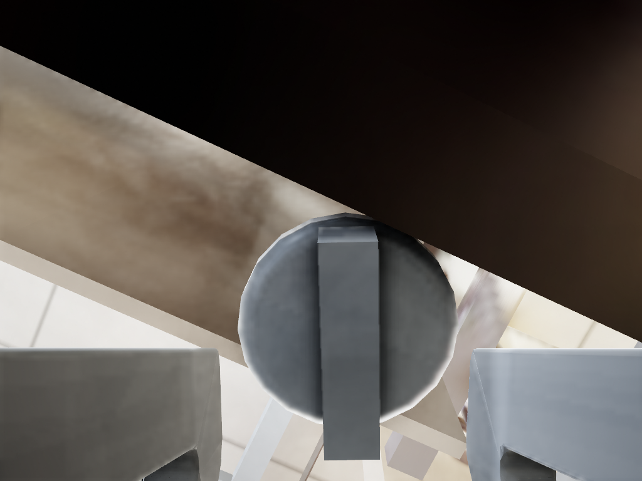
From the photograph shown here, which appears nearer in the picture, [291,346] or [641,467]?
[641,467]

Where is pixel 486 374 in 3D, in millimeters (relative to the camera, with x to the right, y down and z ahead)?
(18, 15, 72)

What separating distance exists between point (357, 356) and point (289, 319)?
13mm

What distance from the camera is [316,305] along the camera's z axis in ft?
0.319

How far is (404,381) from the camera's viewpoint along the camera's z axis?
0.327ft

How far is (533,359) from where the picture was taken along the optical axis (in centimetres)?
5.7

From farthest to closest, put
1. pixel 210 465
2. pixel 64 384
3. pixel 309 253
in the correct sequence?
pixel 309 253 > pixel 210 465 > pixel 64 384

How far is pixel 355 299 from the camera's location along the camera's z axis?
0.287ft

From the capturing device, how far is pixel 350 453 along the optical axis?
93mm

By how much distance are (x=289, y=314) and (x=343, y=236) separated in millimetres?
16

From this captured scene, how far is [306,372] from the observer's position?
0.327 ft

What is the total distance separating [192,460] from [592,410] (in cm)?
4.0

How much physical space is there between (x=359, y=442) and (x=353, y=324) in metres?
0.018

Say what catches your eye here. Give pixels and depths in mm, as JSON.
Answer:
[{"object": "stove knob", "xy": [326, 290], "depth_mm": 87}]

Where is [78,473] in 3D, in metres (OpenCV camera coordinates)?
(-0.014, 0.013, 0.037)

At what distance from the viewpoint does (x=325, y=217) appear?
10.0 centimetres

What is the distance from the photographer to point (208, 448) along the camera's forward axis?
2.84 inches

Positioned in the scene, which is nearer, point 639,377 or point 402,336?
point 639,377
